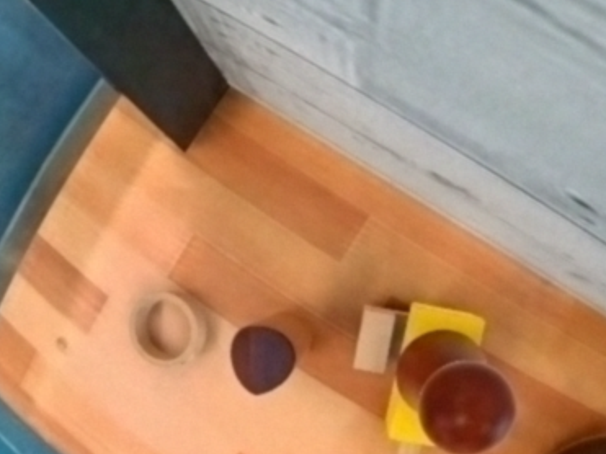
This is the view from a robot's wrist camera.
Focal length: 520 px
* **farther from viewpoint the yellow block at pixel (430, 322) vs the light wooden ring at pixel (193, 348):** The light wooden ring.
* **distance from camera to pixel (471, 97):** 10.8 cm.
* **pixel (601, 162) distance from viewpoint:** 9.5 cm.
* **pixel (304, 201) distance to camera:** 27.5 cm.
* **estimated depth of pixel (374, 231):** 27.0 cm.
